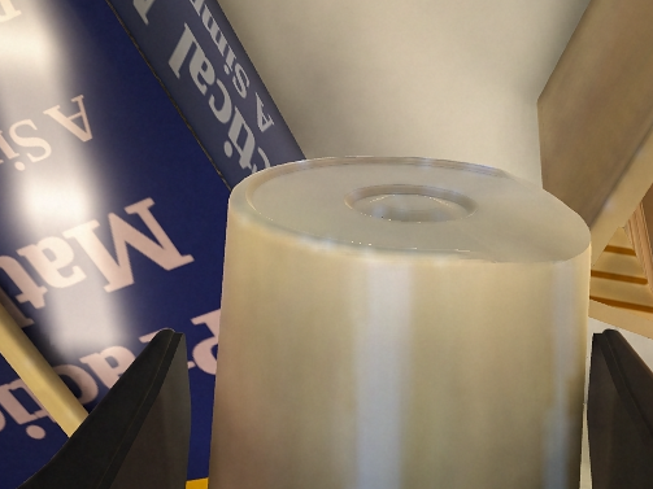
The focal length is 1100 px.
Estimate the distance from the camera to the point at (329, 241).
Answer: 9.8 centimetres
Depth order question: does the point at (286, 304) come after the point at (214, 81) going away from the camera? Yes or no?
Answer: no
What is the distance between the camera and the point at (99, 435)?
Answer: 10.4 centimetres
